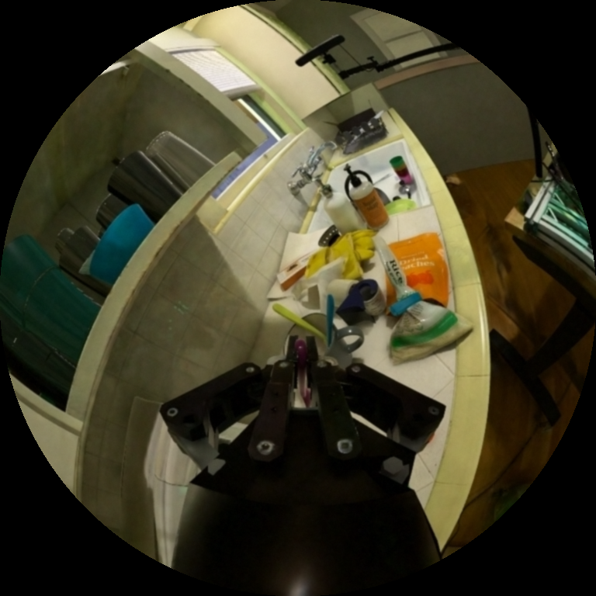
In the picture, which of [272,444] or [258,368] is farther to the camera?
[258,368]

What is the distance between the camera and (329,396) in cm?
7.9

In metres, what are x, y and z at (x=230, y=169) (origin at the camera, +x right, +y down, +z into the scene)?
(-0.095, -0.179, 0.238)

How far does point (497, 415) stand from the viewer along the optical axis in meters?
0.554

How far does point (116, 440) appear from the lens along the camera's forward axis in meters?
0.246

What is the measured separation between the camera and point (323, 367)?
107 millimetres

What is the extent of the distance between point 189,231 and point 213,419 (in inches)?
19.92

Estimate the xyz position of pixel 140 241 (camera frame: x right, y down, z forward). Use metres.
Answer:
(-0.180, -0.064, 0.182)

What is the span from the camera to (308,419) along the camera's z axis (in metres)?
0.077

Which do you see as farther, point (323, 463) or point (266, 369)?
point (266, 369)

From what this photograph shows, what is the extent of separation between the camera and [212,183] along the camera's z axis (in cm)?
21.8

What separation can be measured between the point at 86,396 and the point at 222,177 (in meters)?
0.294

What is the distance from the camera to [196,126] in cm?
24.3

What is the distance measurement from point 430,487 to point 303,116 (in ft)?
5.351

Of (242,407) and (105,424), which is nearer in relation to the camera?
(242,407)

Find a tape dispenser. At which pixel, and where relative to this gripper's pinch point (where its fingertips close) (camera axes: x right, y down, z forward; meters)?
[367,293], offset (0.136, -0.047, 0.239)

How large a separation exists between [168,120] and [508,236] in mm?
1916

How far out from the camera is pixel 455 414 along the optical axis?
0.190 m
